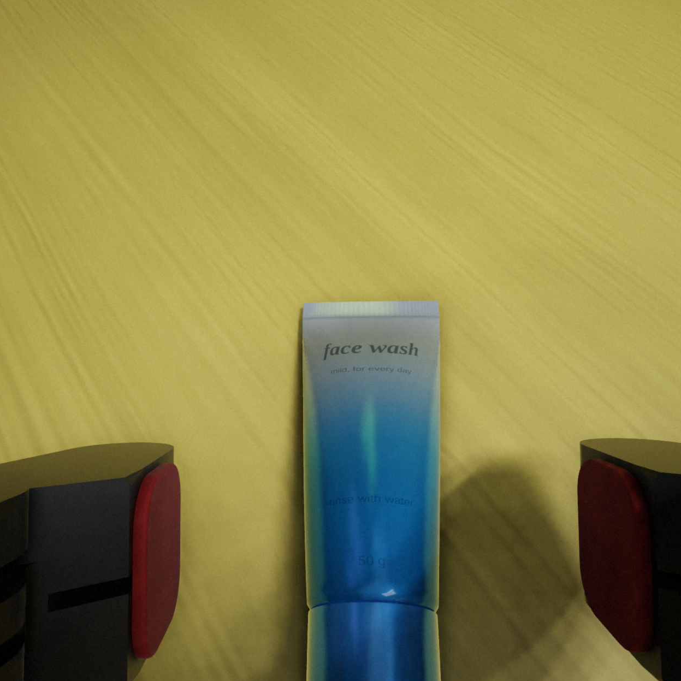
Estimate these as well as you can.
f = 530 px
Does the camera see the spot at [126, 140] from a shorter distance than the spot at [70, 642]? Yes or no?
No
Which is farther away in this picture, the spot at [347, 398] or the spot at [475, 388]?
spot at [475, 388]
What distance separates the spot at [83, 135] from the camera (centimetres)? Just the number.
25.5
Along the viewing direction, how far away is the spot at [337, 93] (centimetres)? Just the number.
27.1
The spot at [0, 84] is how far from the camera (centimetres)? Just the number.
27.6
